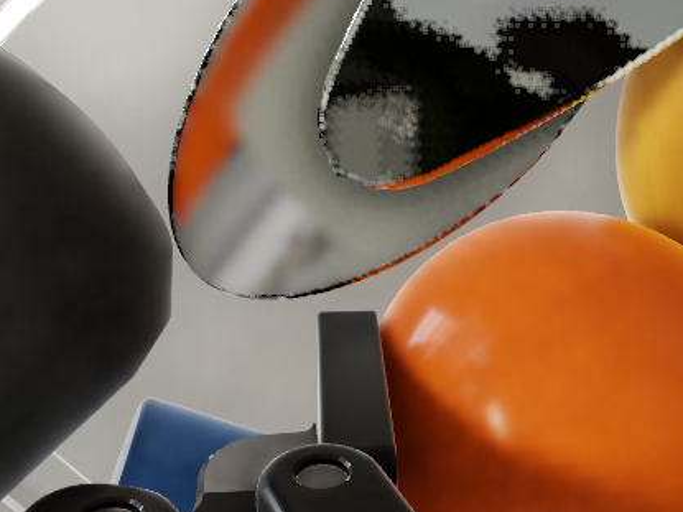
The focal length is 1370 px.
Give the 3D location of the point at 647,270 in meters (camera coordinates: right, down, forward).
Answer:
(0.034, 0.002, 0.150)

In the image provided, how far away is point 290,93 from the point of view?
17.1 centimetres

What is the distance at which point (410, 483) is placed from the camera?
152 millimetres

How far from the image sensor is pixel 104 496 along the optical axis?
0.392 feet

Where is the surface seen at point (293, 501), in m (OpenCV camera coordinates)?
(-0.004, 0.021, 0.118)

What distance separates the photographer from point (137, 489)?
120 mm

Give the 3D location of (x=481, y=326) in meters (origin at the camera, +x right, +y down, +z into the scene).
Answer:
(0.015, 0.008, 0.148)

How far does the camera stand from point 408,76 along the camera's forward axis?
155 mm

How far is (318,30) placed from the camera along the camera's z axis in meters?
0.169

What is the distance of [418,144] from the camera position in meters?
0.158

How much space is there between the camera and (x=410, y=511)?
11.7cm

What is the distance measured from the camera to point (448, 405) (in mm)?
147
